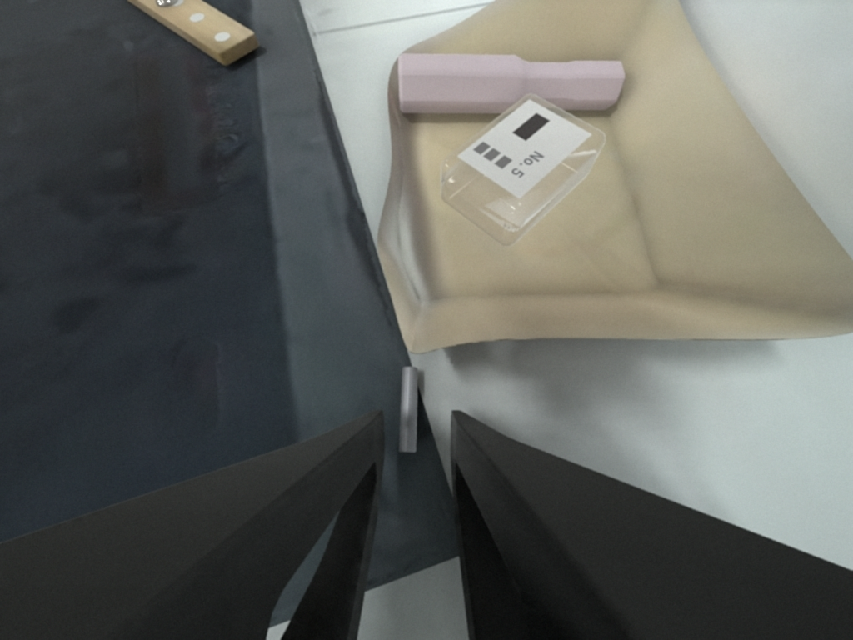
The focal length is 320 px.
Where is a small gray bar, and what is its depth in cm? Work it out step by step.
Position in the image: (411, 432)
Endpoints: (407, 451), (410, 366)
Size in pixels = √((410 - 407)² + (451 - 366)²) = 85 px
Physical size ≈ 2.6 cm
Distance = focal length · physical size / size in pixels = 320 · 2.6 / 85 = 9.8 cm
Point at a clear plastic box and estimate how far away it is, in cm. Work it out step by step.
Position in the image: (518, 162)
Endpoints: (464, 215), (571, 115)
Size in pixels = √((571 - 464)² + (215 - 115)²) = 146 px
Physical size ≈ 5.7 cm
Distance = focal length · physical size / size in pixels = 320 · 5.7 / 146 = 12.5 cm
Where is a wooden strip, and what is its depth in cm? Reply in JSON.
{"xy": [213, 32], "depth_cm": 17.2}
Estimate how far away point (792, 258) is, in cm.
9.2
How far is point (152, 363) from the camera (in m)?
0.115
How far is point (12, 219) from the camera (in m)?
0.138
